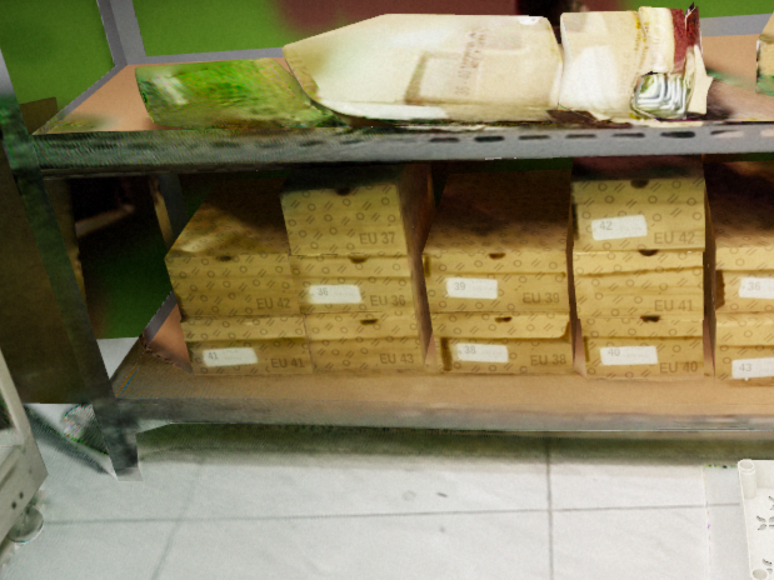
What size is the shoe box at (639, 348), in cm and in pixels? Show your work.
True size ≈ 15.2 cm
Endpoints: (583, 348), (702, 348)
Size in the image = 702 - 583 = 119 px
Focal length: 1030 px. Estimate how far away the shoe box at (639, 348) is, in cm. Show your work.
Distance from the camera = focal length × true size / size in the image = 1030 × 15.2 / 119 = 131.6 cm
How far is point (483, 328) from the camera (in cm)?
138.2
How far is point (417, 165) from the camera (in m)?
1.453
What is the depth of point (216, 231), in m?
1.477
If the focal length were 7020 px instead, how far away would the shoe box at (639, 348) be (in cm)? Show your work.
Distance from the camera = focal length × true size / size in the image = 7020 × 15.2 / 119 = 896.7 cm
